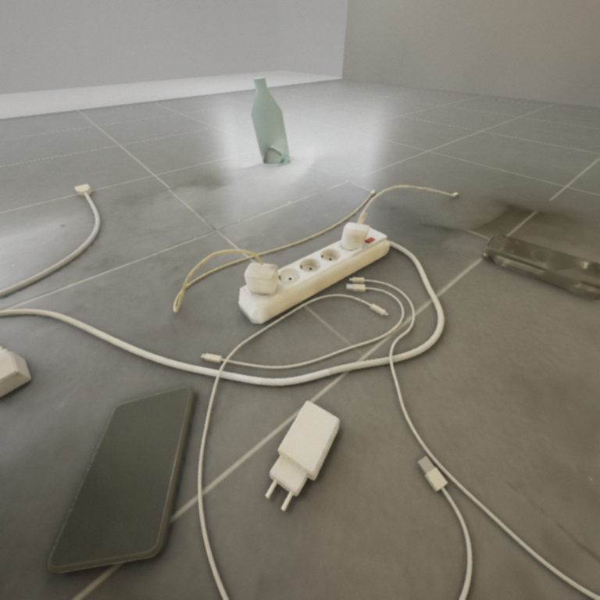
Q1. For the white power strip at (x=331, y=265) and the thin white charging cable at (x=550, y=566), which is farther from the camera?
A1. the white power strip

Q2. For the white charger plug at (x=296, y=456) and the point at (x=298, y=267), which is farther from the camera?
A2. the point at (x=298, y=267)

Q3. For the dark phone at (x=567, y=275) and the white power cord at (x=94, y=330), which is farther from the camera?
A3. the dark phone

Q4. For the green bottle at (x=267, y=113) and the flat grey rounded slab at (x=136, y=441), which is farther from the camera?
A4. the green bottle

Q5. For the point at (x=148, y=351) and the point at (x=123, y=494), which is farther from the camera?
A5. the point at (x=148, y=351)

Q6. i need the depth for the point at (x=17, y=358)
Don't use digits.
A6. thirty-five centimetres

Q7. The point at (x=195, y=369) closer than 74 centimetres to the lens? (Y/N)
A7. Y

Q8. How far away from the viewer does the point at (x=255, y=266) sit? Don't use digits.
A8. thirty-eight centimetres

